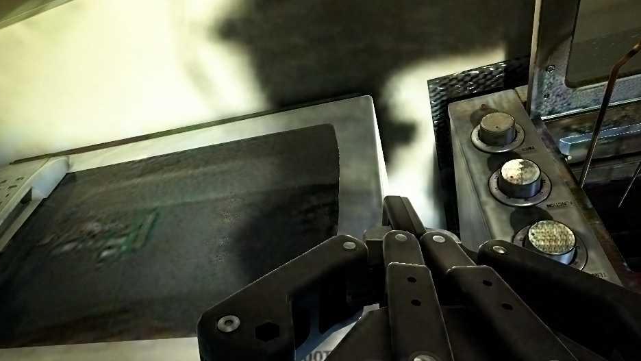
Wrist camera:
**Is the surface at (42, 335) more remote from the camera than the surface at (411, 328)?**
yep

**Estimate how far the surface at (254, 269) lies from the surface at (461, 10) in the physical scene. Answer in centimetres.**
30.5

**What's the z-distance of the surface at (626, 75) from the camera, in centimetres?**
32.1

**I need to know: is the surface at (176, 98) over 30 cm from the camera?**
yep

